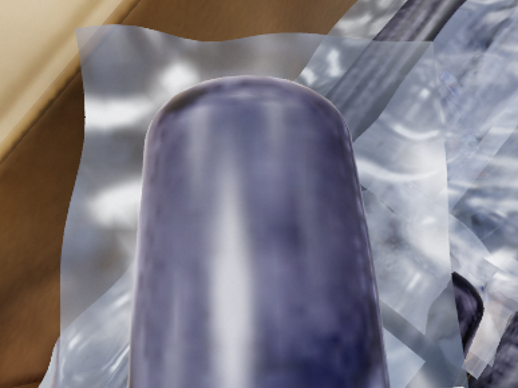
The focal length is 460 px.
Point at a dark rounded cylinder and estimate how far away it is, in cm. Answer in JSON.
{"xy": [233, 273], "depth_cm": 6.9}
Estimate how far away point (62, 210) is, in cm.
14.8
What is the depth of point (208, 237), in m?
0.07
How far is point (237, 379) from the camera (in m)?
0.07
